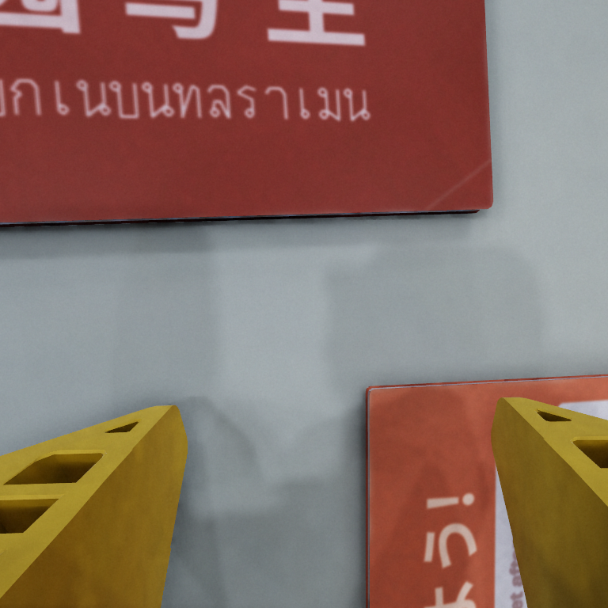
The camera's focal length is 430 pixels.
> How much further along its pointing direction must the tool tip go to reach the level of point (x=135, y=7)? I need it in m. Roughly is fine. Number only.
0.04
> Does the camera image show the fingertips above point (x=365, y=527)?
yep
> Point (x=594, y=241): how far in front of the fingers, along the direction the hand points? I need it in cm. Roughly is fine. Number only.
5
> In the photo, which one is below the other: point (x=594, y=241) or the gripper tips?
the gripper tips
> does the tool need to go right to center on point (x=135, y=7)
nope
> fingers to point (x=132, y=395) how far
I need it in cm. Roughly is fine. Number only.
5
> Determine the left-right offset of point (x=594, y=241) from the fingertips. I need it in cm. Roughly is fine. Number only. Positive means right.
+8
